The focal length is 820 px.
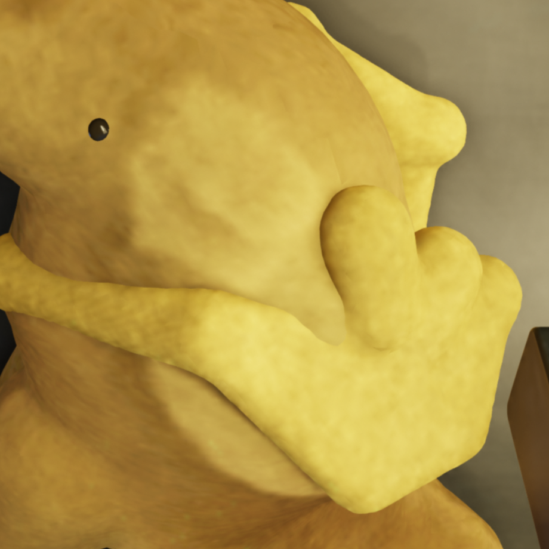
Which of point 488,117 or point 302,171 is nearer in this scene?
point 302,171

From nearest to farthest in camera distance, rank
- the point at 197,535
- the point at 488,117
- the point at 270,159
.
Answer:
the point at 270,159, the point at 197,535, the point at 488,117

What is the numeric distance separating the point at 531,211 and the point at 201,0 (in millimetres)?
90

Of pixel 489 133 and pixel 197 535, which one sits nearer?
pixel 197 535

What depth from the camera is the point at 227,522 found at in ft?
0.394

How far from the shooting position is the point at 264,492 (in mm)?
110

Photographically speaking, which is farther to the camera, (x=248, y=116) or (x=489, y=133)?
(x=489, y=133)

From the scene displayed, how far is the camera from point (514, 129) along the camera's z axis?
155 mm

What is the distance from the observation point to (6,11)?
97 millimetres

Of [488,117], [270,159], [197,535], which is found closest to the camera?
[270,159]

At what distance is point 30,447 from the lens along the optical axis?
126mm

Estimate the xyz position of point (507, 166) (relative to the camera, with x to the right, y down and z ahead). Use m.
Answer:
(0.046, -0.021, 0.159)

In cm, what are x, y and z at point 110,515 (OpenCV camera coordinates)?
(-2.5, 3.7, 12.7)

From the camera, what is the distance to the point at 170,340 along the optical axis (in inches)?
3.75

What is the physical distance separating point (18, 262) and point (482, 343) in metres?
0.064

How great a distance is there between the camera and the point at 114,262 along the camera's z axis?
0.330ft

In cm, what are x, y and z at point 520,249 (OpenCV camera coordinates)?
(5.1, -0.5, 16.9)

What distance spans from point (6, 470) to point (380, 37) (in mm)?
96

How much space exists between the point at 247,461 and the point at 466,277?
0.036 m

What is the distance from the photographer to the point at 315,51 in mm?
104

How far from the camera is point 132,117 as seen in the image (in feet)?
0.314

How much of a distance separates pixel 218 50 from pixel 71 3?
0.062ft

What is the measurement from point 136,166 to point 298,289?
0.024m
